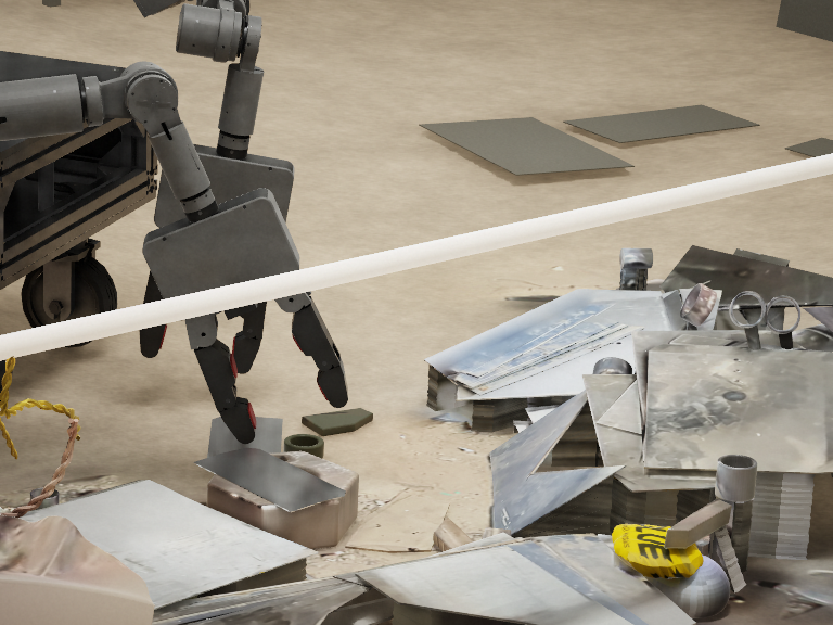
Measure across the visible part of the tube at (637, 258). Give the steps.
Physical size ≈ 4.8 cm
Edge pixels: (619, 258), (652, 258)
Size in pixels = 652 - 619 = 33 px
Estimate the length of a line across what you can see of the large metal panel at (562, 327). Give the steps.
Physical size ≈ 41.9 cm
Edge pixels: (428, 357), (722, 292)
Size in pixels = √((722 - 428)² + (357 - 292)²) = 301 px
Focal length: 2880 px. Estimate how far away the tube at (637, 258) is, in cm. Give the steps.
Distance from the camera = focal length · physical size / size in pixels = 2880 · 4.8 / 33 = 418.9 cm
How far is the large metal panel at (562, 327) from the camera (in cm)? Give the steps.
Distance from the camera = focal length · physical size / size in pixels = 2880 · 41.9 / 301 = 400.9 cm
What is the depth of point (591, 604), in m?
3.27
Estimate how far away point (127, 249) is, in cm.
466.5
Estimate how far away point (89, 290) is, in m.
4.13
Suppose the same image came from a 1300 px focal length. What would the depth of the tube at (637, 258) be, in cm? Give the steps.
Distance from the camera = focal length · physical size / size in pixels = 1300 · 4.8 / 33 = 189.1 cm
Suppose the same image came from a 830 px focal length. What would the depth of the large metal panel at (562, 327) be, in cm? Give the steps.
Distance from the camera = focal length · physical size / size in pixels = 830 · 41.9 / 301 = 115.5 cm
